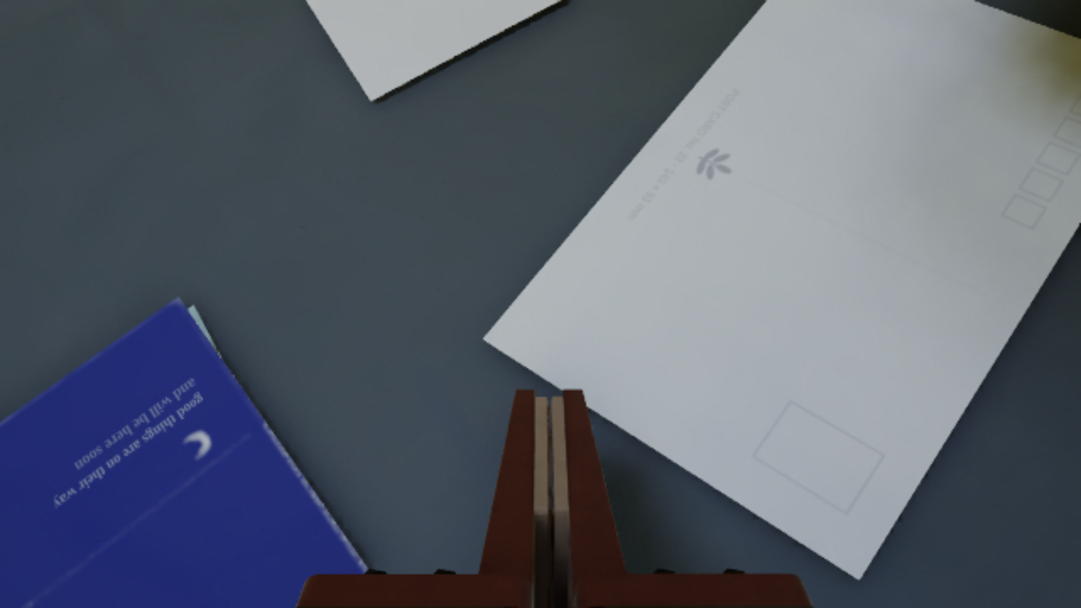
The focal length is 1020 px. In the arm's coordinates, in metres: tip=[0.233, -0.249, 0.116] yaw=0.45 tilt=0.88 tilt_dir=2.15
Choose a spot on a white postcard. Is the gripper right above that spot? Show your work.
White postcard: pixel (793, 235)
Spot straight below the gripper: (568, 502)
Error right in the image ≈ 0.052 m
Error up in the image ≈ 0.058 m
Image right, in the arm's axes = (cos(yaw), sin(yaw)) = (cos(0.45), sin(0.45)) = (0.900, 0.435)
Image up, in the arm's axes = (-sin(yaw), cos(yaw)) = (-0.435, 0.900)
Move = error right × image right + error up × image up = 0.052 × (0.900, 0.435) + 0.058 × (-0.435, 0.900) = (0.022, 0.075) m
Target = tip + move = (0.233, -0.249) + (0.022, 0.075) = (0.255, -0.174) m
Length of the move = √(0.022² + 0.075²) = 0.078 m
Lined up (within 0.02 m)? 0.078 ≥ 0.02, so no
